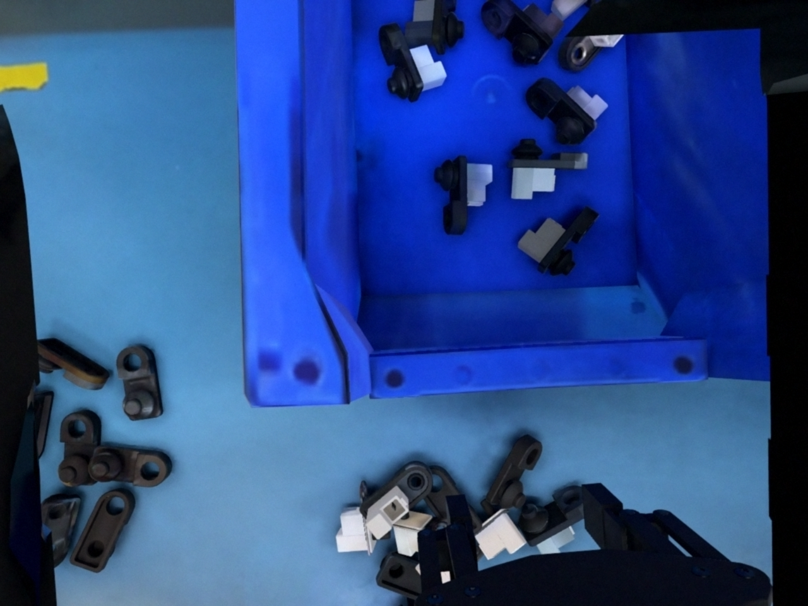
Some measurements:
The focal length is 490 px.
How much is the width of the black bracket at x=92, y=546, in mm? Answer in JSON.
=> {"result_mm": 21}
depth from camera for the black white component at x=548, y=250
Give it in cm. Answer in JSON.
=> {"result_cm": 28.9}
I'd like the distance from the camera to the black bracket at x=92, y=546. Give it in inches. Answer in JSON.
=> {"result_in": 12.0}
